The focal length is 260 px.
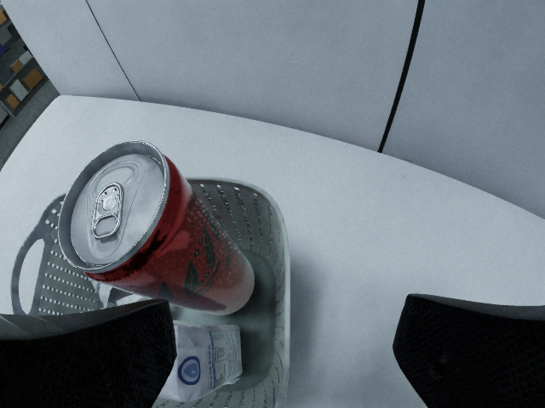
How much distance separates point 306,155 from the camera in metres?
0.260

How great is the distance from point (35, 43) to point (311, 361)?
0.780m

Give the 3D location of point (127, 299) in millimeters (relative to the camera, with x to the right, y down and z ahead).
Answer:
(-113, 75, 167)

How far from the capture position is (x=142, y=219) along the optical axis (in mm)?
75

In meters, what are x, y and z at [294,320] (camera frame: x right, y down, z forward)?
(0.017, 0.093, 0.187)

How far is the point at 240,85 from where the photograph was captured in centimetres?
26.5

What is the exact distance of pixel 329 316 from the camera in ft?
0.605

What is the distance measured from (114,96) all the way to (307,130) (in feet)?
1.312

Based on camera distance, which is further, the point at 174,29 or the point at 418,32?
the point at 174,29

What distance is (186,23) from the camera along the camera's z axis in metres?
0.210

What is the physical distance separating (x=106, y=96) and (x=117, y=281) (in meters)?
0.522

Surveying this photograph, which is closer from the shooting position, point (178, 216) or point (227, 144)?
point (178, 216)

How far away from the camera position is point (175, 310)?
19.7 cm

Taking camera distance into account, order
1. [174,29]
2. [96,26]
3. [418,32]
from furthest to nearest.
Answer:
[96,26], [174,29], [418,32]

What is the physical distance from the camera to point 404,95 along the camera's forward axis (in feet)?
0.600

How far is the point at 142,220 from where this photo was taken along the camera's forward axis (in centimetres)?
7.5

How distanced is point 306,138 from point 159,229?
0.225 meters
